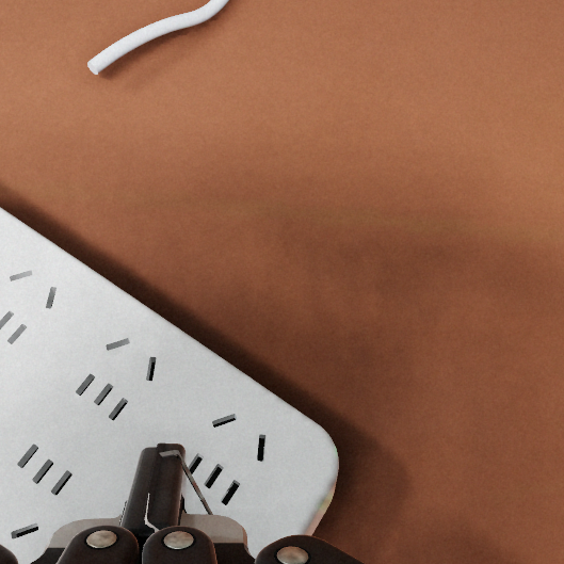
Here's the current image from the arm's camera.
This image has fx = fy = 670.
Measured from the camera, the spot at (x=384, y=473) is 0.225 m away.
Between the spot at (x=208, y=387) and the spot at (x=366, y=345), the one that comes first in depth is the spot at (x=208, y=387).
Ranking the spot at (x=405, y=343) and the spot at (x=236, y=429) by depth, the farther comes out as the spot at (x=405, y=343).
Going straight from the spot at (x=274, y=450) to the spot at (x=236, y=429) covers 0.013 m.
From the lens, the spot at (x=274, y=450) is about 0.201 m away.
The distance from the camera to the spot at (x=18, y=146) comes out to 0.266 m.
